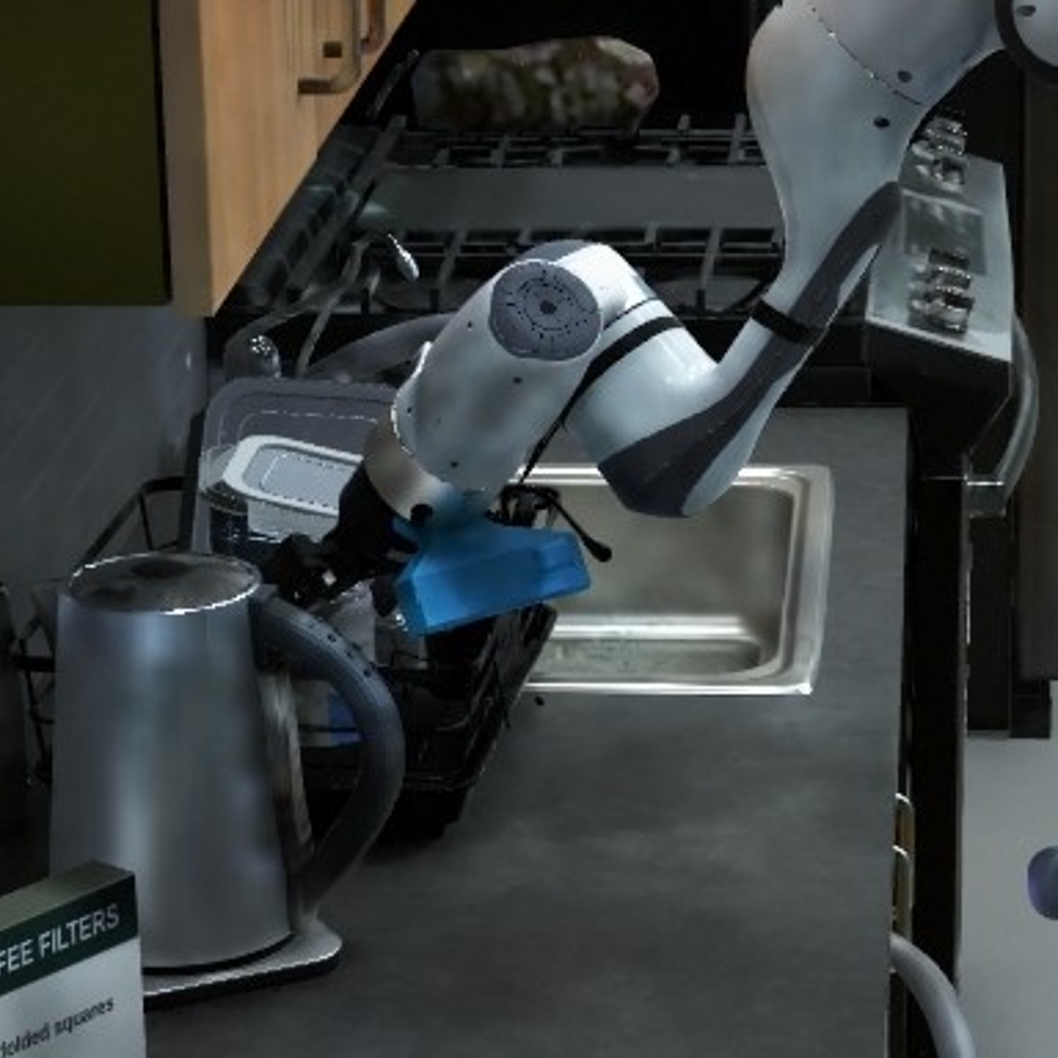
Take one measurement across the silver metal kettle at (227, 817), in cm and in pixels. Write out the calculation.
Real span ≈ 24.5 cm
Opposite edges: (207, 551), (239, 966)
Span in the image = √((239 − 207)² + (966 − 551)²) = 416 px
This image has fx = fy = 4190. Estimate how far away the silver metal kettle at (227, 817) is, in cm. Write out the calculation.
Depth = focal length × real span ÷ span in the image = 4190 × 24.5 ÷ 416 = 246.8 cm
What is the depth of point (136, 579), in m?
2.438
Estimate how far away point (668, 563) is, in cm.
345.6
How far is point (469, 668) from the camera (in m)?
2.628
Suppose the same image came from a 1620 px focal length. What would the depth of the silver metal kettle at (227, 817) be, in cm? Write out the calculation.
Depth = focal length × real span ÷ span in the image = 1620 × 24.5 ÷ 416 = 95.4 cm
